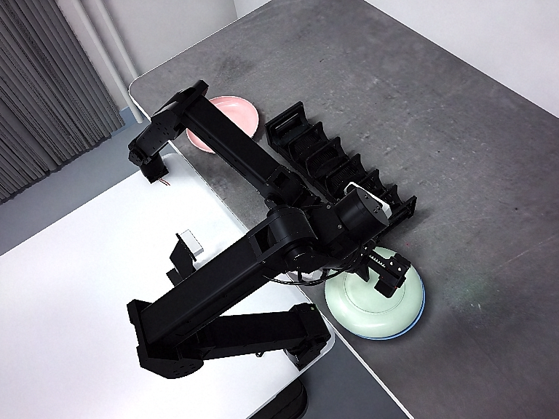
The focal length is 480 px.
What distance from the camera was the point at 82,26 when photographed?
1.93 metres

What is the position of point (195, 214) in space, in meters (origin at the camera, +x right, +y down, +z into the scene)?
(-0.204, 0.013, 1.154)

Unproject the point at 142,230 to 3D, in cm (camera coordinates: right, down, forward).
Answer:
(-33.0, 5.2, 114.5)

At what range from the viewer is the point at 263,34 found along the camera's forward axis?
4.857 feet

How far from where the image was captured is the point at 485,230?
1.05m

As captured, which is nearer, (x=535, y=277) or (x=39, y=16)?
(x=535, y=277)

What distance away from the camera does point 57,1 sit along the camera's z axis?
1.80 metres

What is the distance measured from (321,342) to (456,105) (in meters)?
0.76

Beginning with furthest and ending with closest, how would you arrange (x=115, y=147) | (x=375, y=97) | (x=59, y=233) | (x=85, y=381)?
(x=115, y=147) → (x=375, y=97) → (x=59, y=233) → (x=85, y=381)

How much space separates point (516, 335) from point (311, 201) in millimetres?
484

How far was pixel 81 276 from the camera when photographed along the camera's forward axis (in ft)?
3.59

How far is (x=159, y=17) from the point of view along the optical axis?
6.949 feet

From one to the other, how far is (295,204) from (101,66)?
5.219ft

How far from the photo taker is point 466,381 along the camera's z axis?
891 millimetres

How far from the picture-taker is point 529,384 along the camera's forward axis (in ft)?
2.87

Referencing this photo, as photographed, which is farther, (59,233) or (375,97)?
(375,97)

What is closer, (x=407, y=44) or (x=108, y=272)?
(x=108, y=272)

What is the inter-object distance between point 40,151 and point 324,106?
1483 mm

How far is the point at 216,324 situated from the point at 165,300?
0.13 meters

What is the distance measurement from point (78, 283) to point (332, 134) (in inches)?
28.24

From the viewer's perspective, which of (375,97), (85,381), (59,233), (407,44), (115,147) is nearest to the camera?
(85,381)

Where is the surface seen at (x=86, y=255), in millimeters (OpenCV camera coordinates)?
(-455, 109, 1123)

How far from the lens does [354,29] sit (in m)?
1.45
